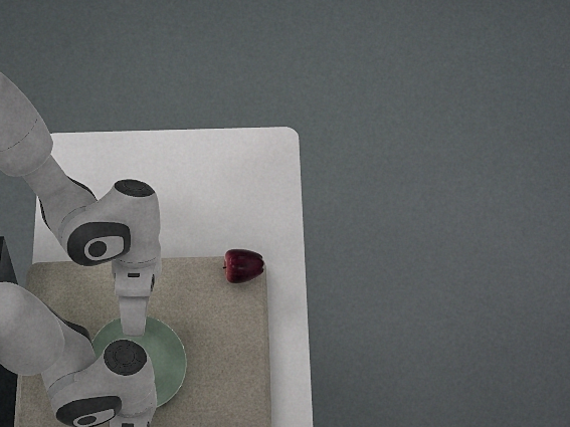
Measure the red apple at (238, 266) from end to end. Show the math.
True span ≈ 7.6 cm
Opposite edges: (224, 266), (263, 266)
Span in the image = 263 − 224 = 39 px
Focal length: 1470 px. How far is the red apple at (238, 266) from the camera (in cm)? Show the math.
Distance from the camera = focal length × true span / span in the image = 1470 × 7.6 / 39 = 286.5 cm
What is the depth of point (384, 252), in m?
3.785
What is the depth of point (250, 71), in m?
4.109
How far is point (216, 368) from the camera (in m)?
2.747
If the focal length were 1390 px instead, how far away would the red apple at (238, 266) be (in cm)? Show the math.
Distance from the camera = focal length × true span / span in the image = 1390 × 7.6 / 39 = 270.9 cm
